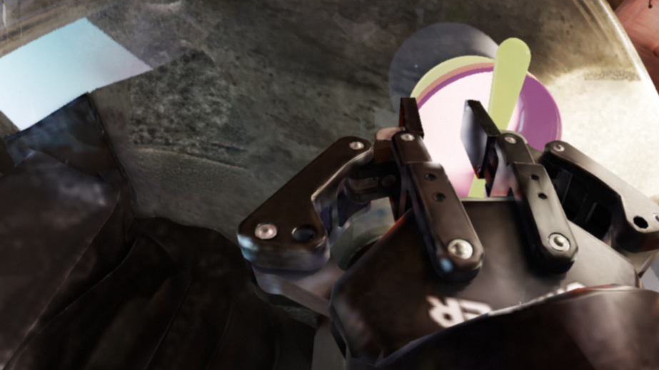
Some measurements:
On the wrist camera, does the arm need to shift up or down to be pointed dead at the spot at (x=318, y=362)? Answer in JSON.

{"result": "down"}

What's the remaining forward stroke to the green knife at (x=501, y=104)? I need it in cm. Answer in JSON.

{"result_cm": 3.6}

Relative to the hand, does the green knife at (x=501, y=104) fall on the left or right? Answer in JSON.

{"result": "right"}

